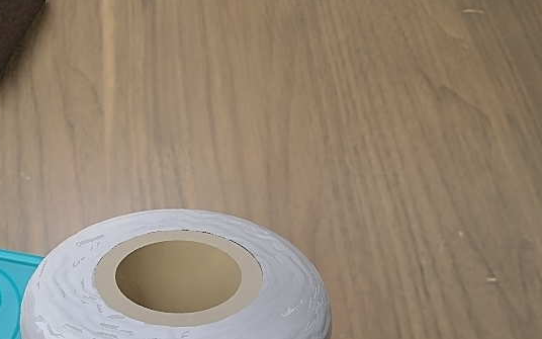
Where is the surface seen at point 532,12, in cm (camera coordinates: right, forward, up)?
(12.6, 37.4, 7.6)

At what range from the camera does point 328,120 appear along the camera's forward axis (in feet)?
1.109

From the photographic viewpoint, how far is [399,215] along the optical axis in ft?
1.030

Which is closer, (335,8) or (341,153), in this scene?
(341,153)

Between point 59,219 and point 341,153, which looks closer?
point 59,219

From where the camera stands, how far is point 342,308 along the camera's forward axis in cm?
29.1

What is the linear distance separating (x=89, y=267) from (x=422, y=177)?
0.237m

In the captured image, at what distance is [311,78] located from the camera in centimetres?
35.1

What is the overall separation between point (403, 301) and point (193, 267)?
191mm

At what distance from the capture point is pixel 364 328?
0.942 feet

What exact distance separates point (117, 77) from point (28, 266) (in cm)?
13.6

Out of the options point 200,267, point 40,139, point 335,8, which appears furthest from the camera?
point 335,8

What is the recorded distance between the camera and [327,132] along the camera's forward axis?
1.099ft

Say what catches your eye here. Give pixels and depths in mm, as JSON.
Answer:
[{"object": "white cylinder", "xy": [169, 301], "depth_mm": 121}]

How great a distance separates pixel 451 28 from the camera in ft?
1.208

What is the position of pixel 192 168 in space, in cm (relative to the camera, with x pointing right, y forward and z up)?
(-3.5, 32.3, 0.0)

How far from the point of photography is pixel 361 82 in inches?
13.78
